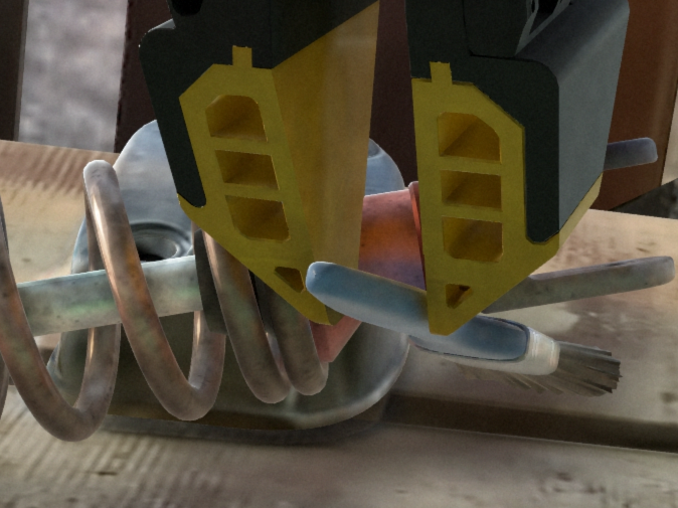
[INFO] estimated depth of the grey shock absorber seen at (x=262, y=321): 39.6cm
[INFO] estimated depth of the blue handled paint brush seen at (x=369, y=300): 34.4cm
[INFO] estimated depth of the spot at pixel (x=182, y=83): 34.2cm
